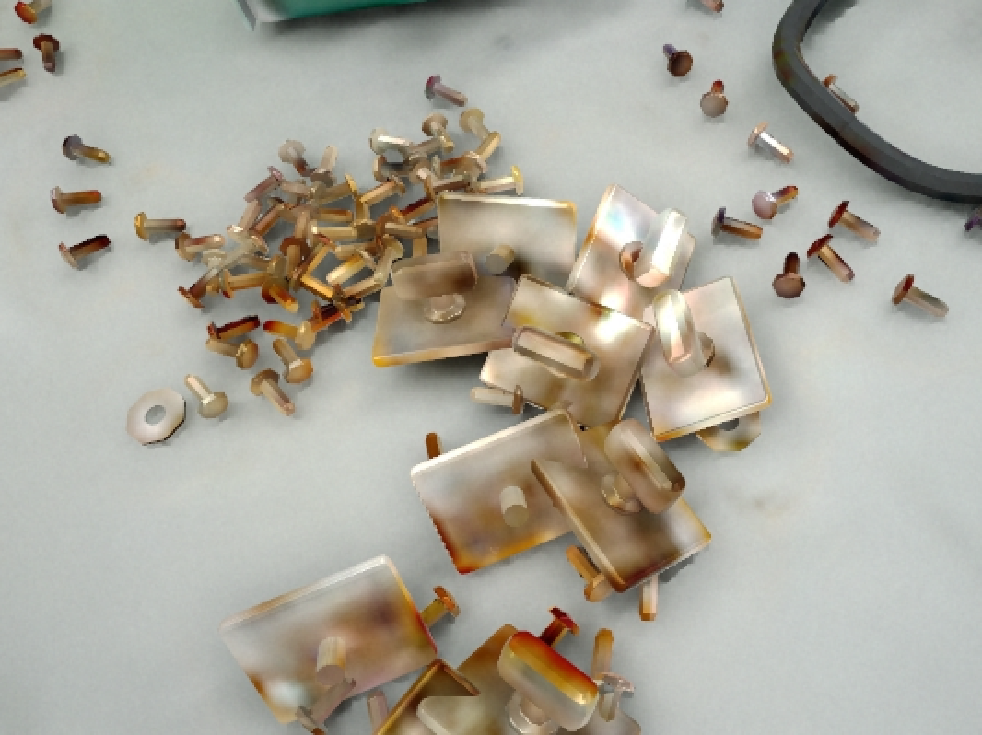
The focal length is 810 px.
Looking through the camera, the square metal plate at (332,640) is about 0.11 m away.
